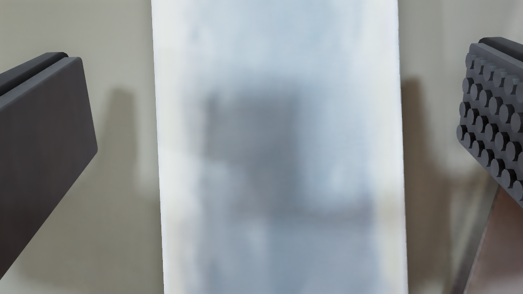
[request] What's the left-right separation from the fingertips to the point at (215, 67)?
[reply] Roughly 13 mm to the left.
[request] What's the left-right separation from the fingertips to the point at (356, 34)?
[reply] Roughly 20 mm to the right.
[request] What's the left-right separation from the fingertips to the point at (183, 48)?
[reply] Roughly 21 mm to the left.
